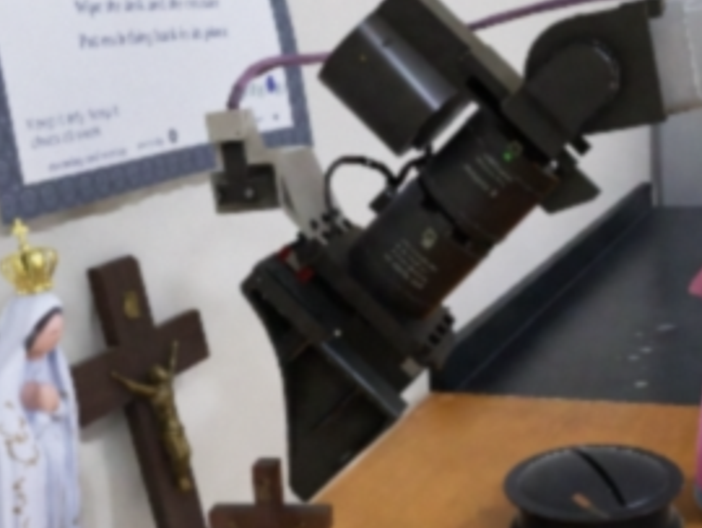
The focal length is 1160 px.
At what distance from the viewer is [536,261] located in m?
1.581

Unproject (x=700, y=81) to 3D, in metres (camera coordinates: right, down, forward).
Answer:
(0.163, -0.085, 0.521)

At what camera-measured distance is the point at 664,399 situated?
1.166m

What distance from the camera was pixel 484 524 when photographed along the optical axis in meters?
0.916

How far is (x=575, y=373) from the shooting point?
4.179 feet

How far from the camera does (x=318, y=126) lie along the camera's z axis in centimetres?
102.1

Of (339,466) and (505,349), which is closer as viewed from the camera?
(339,466)

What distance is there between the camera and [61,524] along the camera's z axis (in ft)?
2.064

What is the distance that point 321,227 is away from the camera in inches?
24.13

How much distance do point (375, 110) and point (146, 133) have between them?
0.256m

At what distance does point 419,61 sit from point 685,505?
499mm

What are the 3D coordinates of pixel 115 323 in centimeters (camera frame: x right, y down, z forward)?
(-14.5, 3.7, 75.7)

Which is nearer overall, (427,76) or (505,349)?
(427,76)

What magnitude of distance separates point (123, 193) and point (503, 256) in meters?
0.750

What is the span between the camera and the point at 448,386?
124.2cm

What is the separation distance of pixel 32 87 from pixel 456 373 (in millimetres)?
677
